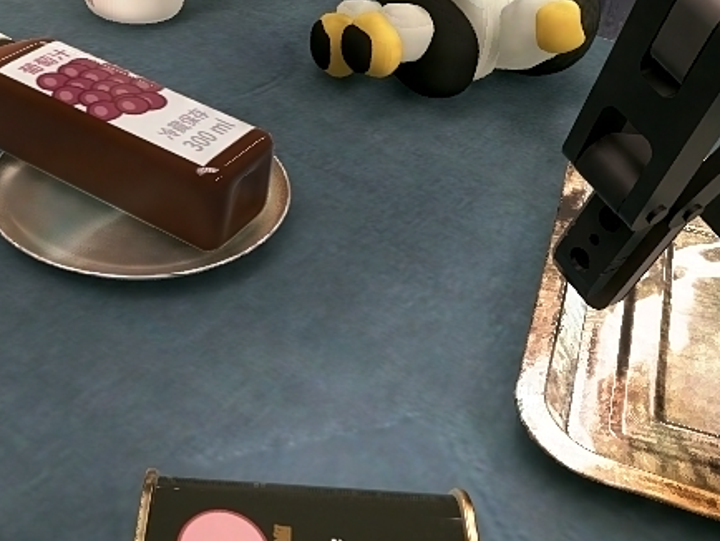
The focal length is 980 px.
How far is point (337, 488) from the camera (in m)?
0.28
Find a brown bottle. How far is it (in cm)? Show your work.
Position in the image: (22, 112)
Edges: (90, 195), (142, 78)
Size in the image = √((142 - 90)² + (195 - 78)²) = 128 px
True size ≈ 5.9 cm
Depth = focal length × true size / size in the image = 980 × 5.9 / 128 = 45.2 cm
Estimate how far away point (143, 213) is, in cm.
43.0
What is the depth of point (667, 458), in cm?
36.1
